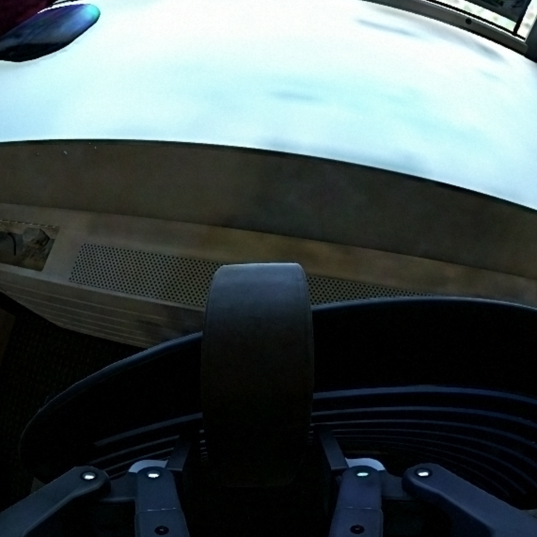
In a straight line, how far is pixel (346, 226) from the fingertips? about 32.1cm
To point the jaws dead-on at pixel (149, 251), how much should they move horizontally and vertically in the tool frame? left 14.3cm and up 10.4cm
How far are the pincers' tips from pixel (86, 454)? about 9.0cm
